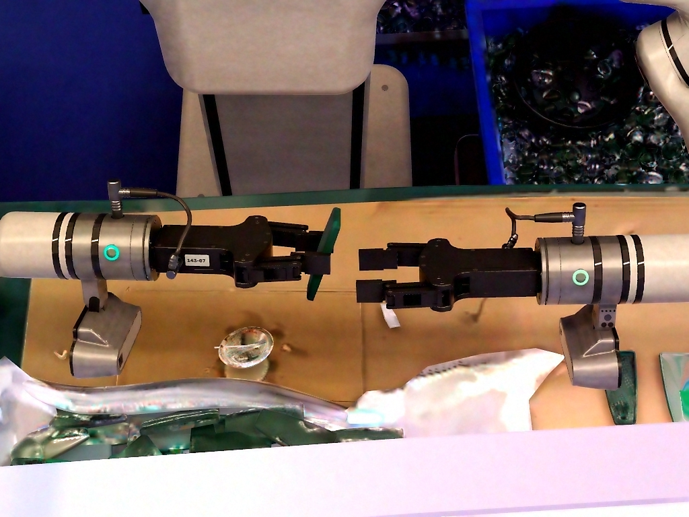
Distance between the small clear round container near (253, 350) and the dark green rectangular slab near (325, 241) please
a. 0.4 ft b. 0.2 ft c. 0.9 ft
c.
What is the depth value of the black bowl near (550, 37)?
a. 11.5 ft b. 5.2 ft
b.
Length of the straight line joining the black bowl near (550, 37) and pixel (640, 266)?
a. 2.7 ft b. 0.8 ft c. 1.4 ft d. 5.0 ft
a.
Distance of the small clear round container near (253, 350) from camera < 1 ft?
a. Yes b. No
b.
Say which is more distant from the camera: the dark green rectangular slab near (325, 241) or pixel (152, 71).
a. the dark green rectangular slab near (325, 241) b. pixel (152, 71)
b.
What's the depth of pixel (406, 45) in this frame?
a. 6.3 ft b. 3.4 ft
a.
